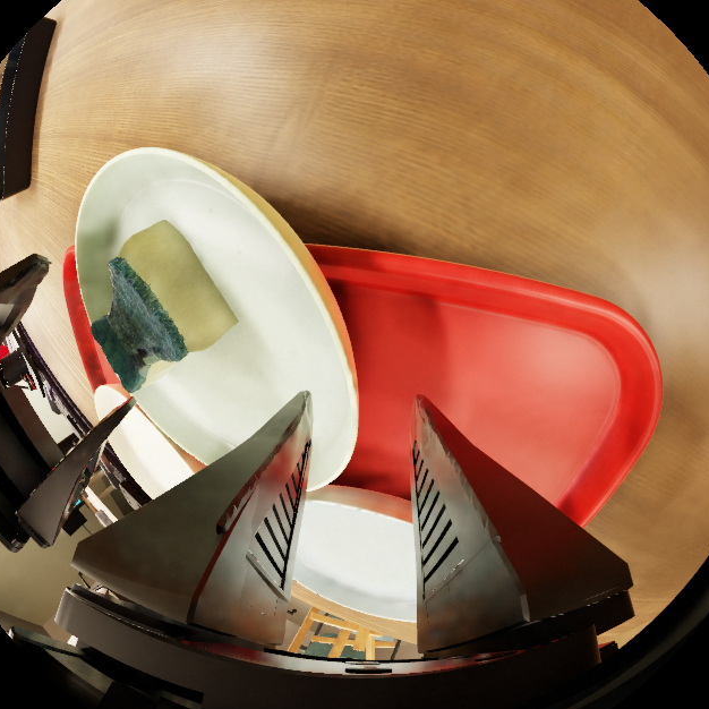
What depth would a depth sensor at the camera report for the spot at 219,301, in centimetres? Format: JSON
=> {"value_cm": 11.5}
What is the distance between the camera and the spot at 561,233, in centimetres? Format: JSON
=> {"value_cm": 8.2}
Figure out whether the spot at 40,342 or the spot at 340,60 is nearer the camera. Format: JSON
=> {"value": "spot at 340,60"}
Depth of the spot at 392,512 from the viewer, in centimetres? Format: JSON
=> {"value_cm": 13.4}
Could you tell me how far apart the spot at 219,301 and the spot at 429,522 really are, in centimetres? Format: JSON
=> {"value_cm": 10.8}
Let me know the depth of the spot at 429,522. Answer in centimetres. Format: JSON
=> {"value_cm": 6.7}
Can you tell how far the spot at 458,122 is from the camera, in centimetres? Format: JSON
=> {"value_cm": 7.8}
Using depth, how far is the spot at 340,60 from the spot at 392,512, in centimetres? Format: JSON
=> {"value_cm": 19.3}
